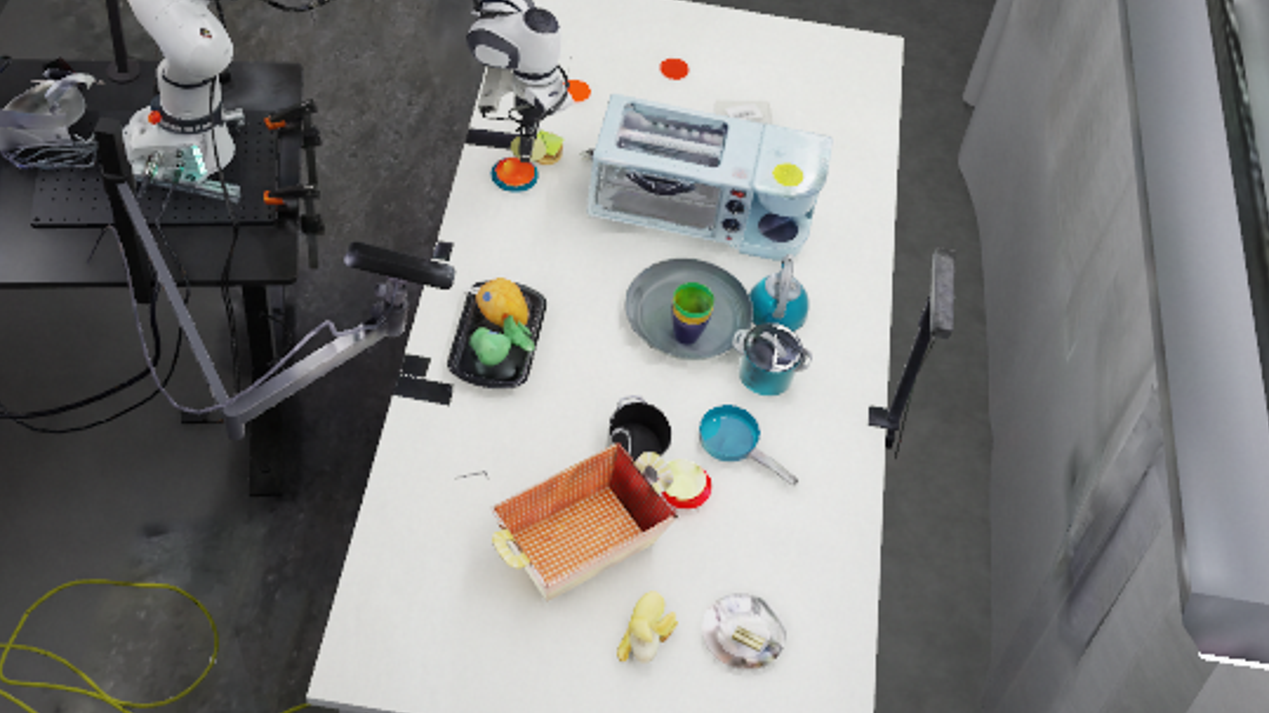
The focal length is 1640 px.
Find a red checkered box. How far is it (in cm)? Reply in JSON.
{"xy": [549, 537], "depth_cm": 284.0}
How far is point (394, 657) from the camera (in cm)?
267.7
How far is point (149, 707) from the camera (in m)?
3.367
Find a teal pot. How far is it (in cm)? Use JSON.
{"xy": [771, 382], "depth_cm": 305.9}
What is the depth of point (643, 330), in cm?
316.0
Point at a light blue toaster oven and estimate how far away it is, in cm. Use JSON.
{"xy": [768, 201], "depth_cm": 319.8}
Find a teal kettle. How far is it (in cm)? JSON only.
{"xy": [768, 307], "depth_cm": 316.6}
